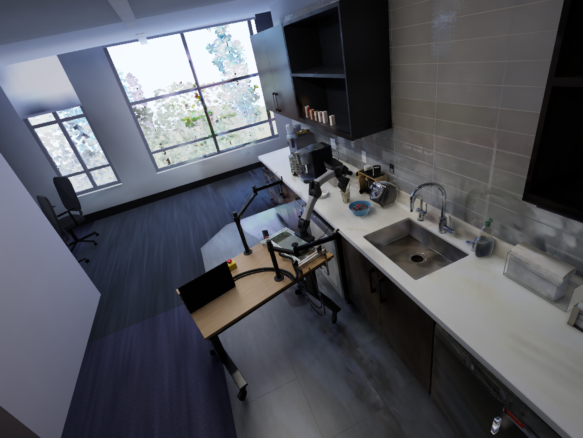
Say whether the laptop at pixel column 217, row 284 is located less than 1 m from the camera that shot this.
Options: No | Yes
No
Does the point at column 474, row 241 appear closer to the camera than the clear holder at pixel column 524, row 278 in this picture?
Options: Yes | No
No
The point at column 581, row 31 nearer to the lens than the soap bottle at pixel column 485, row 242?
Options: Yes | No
Yes
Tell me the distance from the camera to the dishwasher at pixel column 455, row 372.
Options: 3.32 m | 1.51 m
1.51 m
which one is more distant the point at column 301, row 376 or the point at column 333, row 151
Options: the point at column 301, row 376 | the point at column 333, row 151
the point at column 333, row 151
